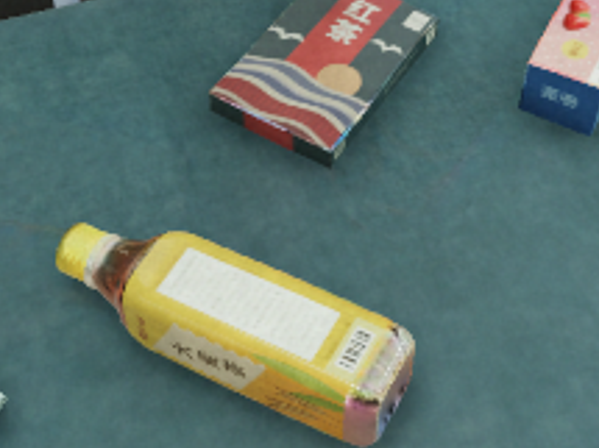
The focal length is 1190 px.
Q: depth of the point at (349, 121)
Give it in metres.
A: Roughly 0.774 meters from the viewpoint.
Q: depth of the point at (352, 29)
Give it in metres.
A: Roughly 0.823 meters from the viewpoint.
Q: depth of the yellow tea bottle seen at (182, 274)
Give it in metres.
A: Roughly 0.657 meters from the viewpoint.
Q: depth of the point at (121, 279)
Give it in metres.
A: Roughly 0.665 meters from the viewpoint.
